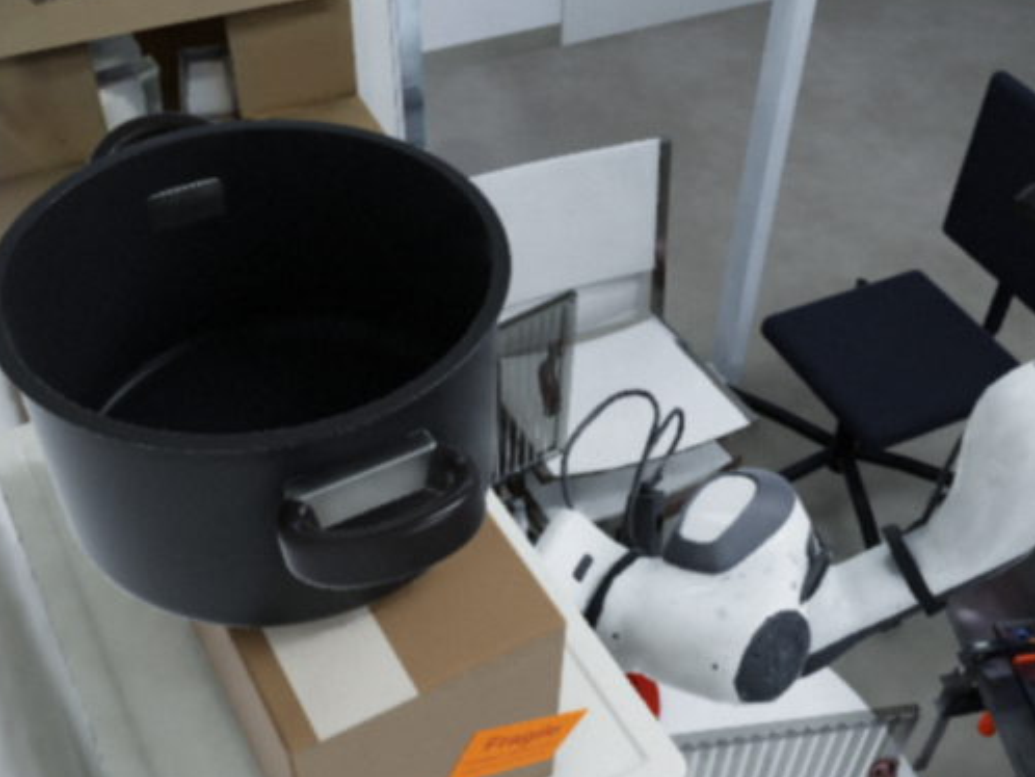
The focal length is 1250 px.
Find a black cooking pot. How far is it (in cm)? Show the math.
Location: (144, 331)
Edges: (222, 624), (256, 120)
Size in the image = sqrt((256 - 222)^2 + (624 - 120)^2) = 505 px
Physical size ≈ 26.7 cm
Depth = focal length * physical size / size in the image = 1250 * 26.7 / 505 = 66.1 cm
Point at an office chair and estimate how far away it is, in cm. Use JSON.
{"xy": [873, 341], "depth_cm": 265.7}
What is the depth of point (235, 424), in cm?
69.5
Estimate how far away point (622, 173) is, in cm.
225.7
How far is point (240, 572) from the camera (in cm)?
56.6
